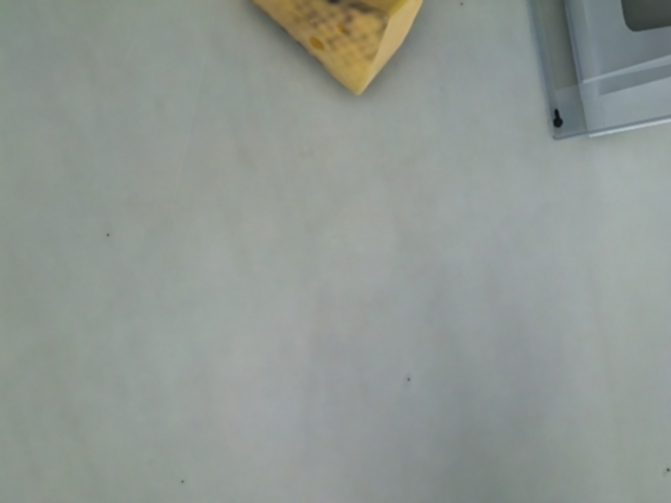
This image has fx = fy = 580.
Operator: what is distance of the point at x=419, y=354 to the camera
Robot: By my estimate, the point at x=419, y=354 is 24.0 centimetres from the camera.
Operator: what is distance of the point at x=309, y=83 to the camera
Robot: By my estimate, the point at x=309, y=83 is 21.7 centimetres from the camera.
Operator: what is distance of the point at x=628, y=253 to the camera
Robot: By my estimate, the point at x=628, y=253 is 28.9 centimetres from the camera.
